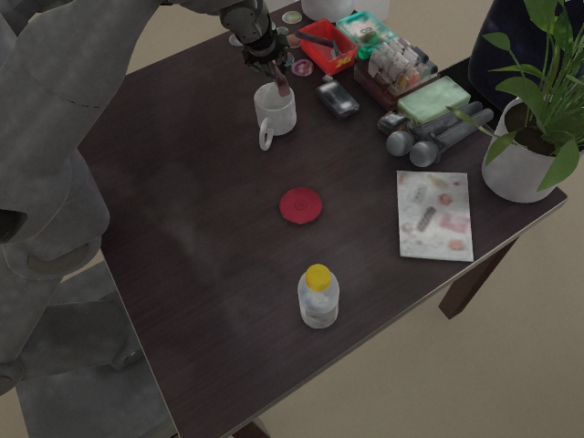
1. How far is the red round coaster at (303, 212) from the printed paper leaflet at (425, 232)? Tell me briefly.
They're about 9.8 inches apart.
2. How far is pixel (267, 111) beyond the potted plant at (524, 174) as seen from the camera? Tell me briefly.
Pixel (267, 111) is farther by 5.8 inches.
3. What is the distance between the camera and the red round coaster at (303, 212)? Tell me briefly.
Its depth is about 37.3 inches.
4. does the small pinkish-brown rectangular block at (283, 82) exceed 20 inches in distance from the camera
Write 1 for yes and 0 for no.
1
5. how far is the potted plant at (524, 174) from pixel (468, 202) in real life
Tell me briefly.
4.8 inches
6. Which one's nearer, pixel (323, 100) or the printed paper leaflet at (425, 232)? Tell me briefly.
That would be the printed paper leaflet at (425, 232).
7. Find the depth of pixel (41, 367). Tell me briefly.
Roughly 42.1 inches from the viewpoint.
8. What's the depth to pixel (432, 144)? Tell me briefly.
Around 37.8 inches.
